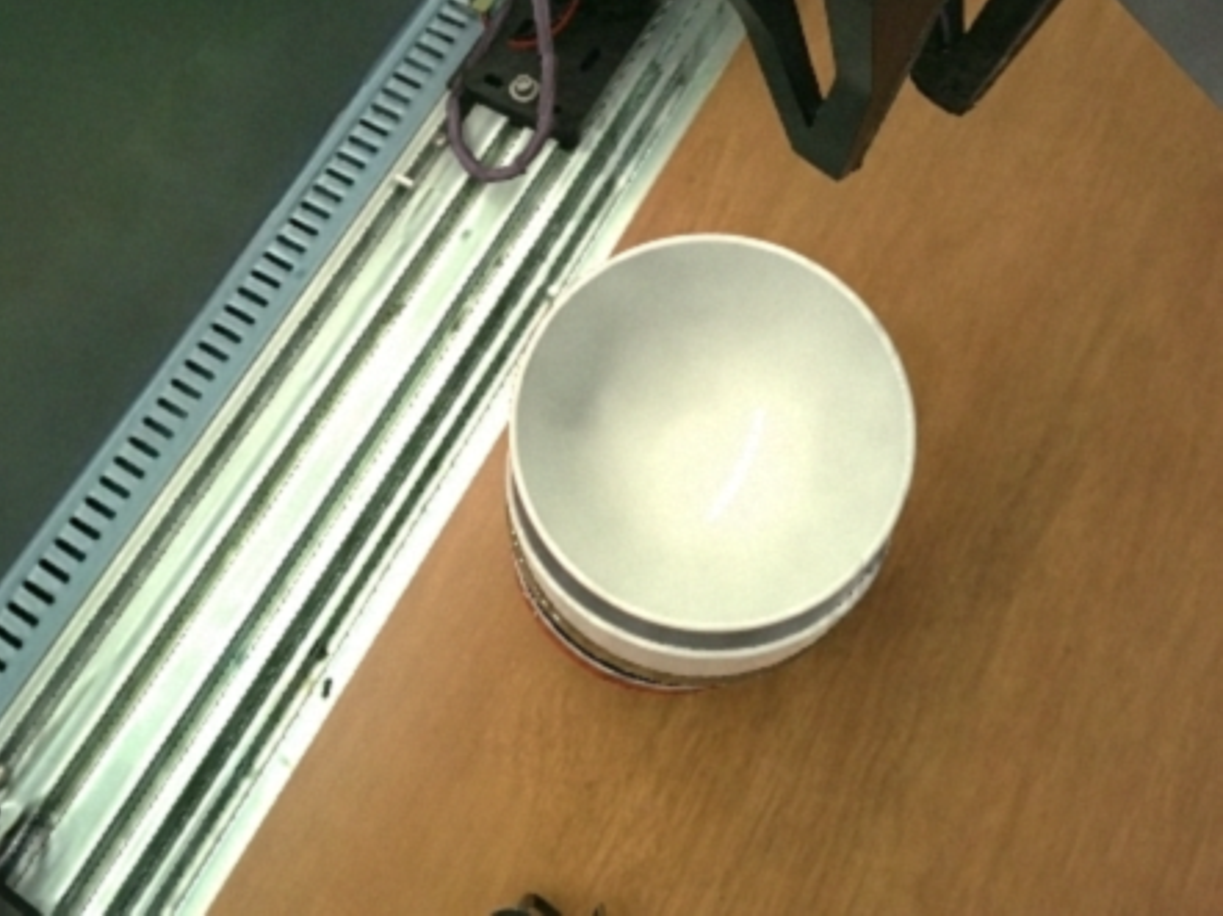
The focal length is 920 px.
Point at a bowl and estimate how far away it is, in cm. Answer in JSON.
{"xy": [701, 507], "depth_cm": 31.0}
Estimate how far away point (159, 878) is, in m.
0.380
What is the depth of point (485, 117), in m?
0.479
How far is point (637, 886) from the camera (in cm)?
36.1
